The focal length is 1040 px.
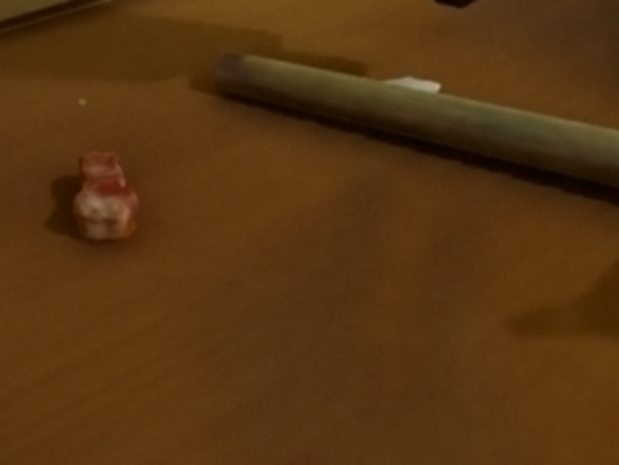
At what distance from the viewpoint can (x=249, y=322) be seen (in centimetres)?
18.9

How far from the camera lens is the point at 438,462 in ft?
0.520

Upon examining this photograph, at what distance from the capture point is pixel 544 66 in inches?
11.22

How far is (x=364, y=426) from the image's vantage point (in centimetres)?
16.6

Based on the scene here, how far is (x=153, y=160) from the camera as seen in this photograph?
9.66 inches

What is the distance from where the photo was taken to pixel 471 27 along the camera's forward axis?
0.313m

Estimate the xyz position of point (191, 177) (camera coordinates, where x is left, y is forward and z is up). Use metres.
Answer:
(0.027, 0.238, 0.013)

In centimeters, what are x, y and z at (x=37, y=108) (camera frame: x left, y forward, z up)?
(7.3, 27.5, 3.3)

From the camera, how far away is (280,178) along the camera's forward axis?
0.235 m

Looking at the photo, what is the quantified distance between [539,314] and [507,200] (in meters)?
0.041

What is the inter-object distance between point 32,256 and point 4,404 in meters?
0.046

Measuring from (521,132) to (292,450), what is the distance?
0.099 meters

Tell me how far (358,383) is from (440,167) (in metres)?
0.077

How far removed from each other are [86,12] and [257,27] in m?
0.062

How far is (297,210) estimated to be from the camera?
0.223m

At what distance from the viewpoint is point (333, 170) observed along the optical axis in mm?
238

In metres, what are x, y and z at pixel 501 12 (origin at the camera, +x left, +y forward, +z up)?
(-0.059, 0.323, 0.068)
